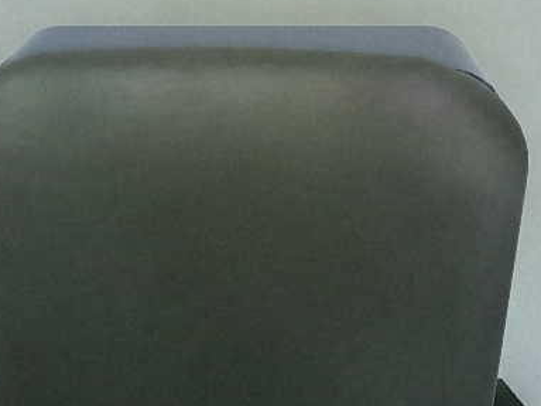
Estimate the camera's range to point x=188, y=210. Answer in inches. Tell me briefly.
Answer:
Somewhere near 3.0 inches.
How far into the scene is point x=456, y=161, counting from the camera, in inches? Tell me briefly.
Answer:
Depth: 2.9 inches.
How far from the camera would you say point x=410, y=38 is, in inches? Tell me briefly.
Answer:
That's 3.6 inches.
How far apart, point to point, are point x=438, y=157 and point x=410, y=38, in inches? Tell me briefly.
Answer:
Approximately 0.9 inches.
